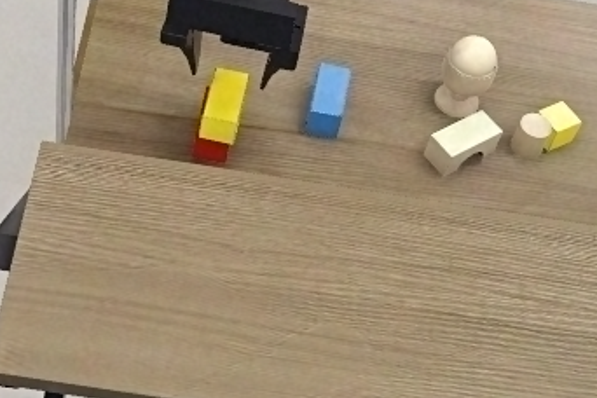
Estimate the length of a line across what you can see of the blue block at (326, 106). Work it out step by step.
Physical size ≈ 6.7 cm
Opposite edges: (321, 135), (335, 66)
Size in the image = √((335 - 321)² + (135 - 66)²) = 70 px
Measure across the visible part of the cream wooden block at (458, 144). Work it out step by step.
Physical size ≈ 6.9 cm
Opposite edges: (427, 160), (497, 125)
Size in the image = √((497 - 427)² + (160 - 125)²) = 78 px
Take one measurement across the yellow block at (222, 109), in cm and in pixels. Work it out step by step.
Physical size ≈ 6.6 cm
Opposite edges: (215, 141), (232, 69)
Size in the image = √((232 - 215)² + (141 - 69)²) = 74 px
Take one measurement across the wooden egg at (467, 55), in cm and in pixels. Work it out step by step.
Physical size ≈ 3.9 cm
Opposite edges: (450, 55), (495, 55)
Size in the image = 495 - 450 = 45 px
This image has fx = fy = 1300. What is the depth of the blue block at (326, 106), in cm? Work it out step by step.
Distance from the camera = focal length · physical size / size in the image = 1300 · 6.7 / 70 = 124.4 cm
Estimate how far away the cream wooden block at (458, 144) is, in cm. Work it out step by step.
Distance from the camera = focal length · physical size / size in the image = 1300 · 6.9 / 78 = 115.0 cm
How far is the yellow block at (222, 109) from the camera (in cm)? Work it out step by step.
Distance from the camera = focal length · physical size / size in the image = 1300 · 6.6 / 74 = 115.9 cm
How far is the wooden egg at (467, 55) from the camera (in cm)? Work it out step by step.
Distance from the camera = focal length · physical size / size in the image = 1300 · 3.9 / 45 = 112.7 cm
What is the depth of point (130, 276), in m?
0.898
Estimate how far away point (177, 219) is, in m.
0.931
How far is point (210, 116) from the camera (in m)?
1.092
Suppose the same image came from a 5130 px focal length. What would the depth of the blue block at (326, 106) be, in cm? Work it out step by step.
Distance from the camera = focal length · physical size / size in the image = 5130 · 6.7 / 70 = 491.0 cm
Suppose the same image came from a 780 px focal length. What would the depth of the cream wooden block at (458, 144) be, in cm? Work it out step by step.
Distance from the camera = focal length · physical size / size in the image = 780 · 6.9 / 78 = 69.0 cm
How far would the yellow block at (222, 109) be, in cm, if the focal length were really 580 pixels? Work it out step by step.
Distance from the camera = focal length · physical size / size in the image = 580 · 6.6 / 74 = 51.7 cm
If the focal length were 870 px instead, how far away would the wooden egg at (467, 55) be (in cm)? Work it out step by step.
Distance from the camera = focal length · physical size / size in the image = 870 · 3.9 / 45 = 75.4 cm
